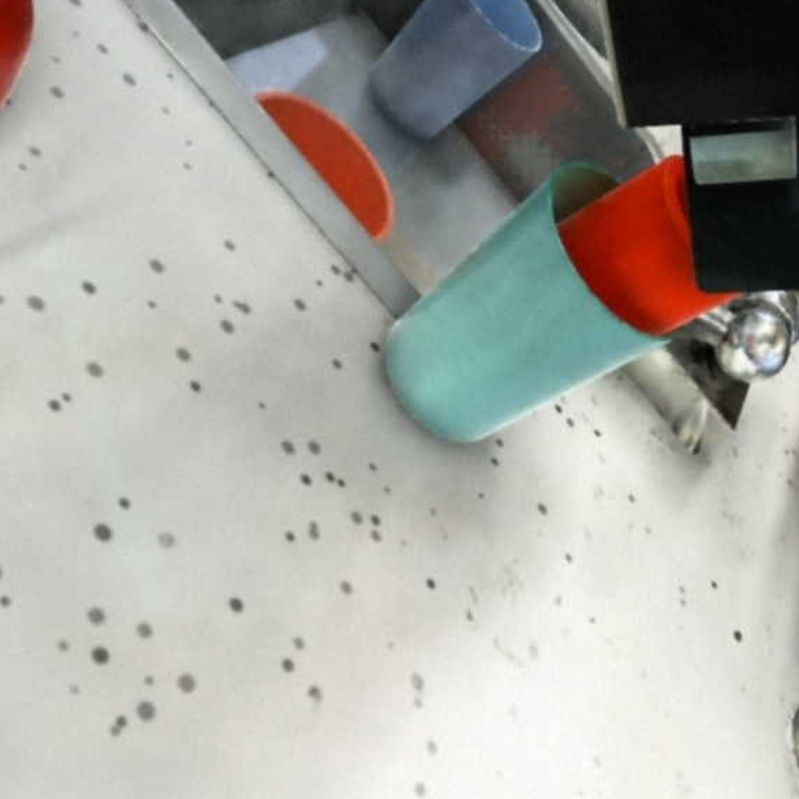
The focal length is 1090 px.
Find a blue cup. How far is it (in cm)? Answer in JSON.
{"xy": [490, 44], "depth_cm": 43.8}
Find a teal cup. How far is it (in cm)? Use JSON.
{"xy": [504, 339], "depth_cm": 24.9}
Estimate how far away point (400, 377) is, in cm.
27.2
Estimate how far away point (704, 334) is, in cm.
34.8
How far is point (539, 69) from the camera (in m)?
0.489
